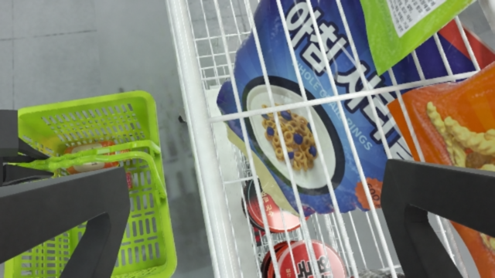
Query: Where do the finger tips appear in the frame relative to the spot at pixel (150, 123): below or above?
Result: Below
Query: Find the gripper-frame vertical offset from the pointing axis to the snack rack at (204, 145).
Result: Down by 41 mm
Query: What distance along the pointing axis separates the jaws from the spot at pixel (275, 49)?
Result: 282 mm
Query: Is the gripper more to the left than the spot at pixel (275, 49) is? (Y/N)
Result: Y
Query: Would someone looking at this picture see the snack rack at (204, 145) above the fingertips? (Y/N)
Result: Y
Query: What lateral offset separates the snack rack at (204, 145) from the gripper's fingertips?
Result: Left by 30 mm
